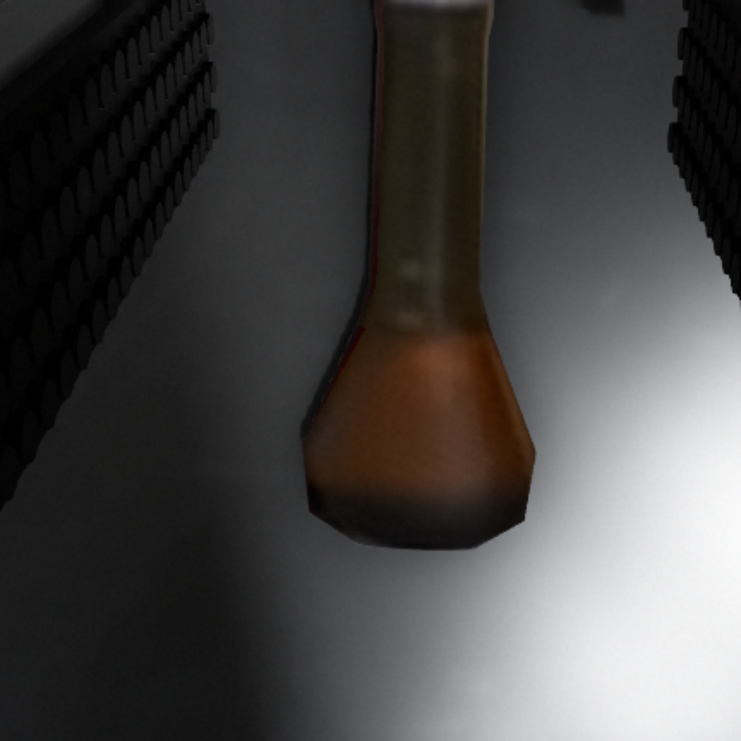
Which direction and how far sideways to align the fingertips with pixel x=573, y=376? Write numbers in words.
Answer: Right by seventeen millimetres
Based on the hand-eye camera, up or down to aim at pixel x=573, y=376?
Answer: Down
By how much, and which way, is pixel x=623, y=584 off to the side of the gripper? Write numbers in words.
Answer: Right by twenty-five millimetres
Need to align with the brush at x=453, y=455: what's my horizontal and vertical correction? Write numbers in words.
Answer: Right by zero millimetres; down by fifty-seven millimetres
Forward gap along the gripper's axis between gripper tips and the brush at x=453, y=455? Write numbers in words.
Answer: Fifteen millimetres
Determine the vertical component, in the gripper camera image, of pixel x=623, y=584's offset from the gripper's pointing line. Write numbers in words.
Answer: Down by eighty millimetres
